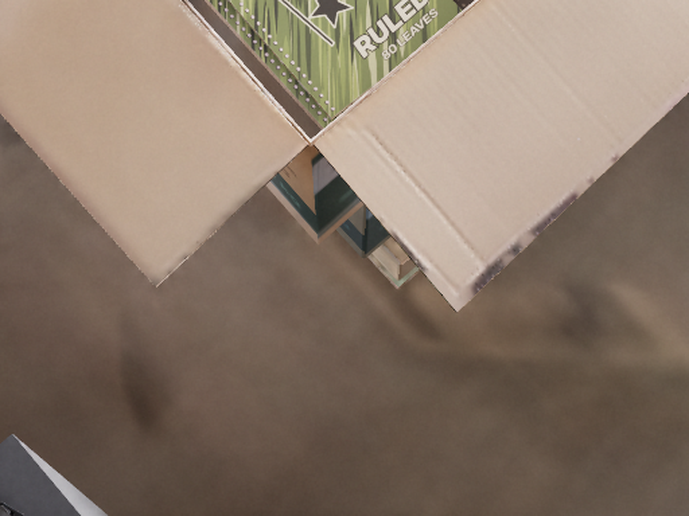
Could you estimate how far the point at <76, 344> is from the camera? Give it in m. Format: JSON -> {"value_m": 2.04}
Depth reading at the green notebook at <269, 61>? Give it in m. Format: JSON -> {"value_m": 1.44}
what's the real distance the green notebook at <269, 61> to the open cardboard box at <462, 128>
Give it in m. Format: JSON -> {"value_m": 0.18}
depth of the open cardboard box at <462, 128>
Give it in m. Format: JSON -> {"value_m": 1.37}
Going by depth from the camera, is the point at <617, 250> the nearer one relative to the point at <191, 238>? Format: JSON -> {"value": false}
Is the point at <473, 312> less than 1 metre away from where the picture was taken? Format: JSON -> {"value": false}
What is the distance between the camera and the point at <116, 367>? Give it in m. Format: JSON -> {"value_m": 2.04}
